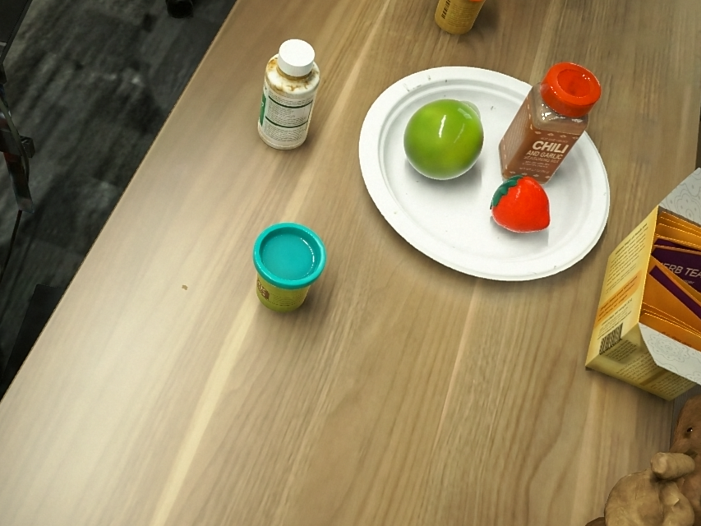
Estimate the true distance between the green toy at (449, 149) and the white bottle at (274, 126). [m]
Approximately 0.140 m.
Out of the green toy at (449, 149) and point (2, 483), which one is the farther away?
The green toy at (449, 149) is deeper.
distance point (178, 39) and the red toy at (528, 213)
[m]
I'd say 1.700 m.
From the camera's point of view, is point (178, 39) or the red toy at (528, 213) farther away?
I'd go with point (178, 39).
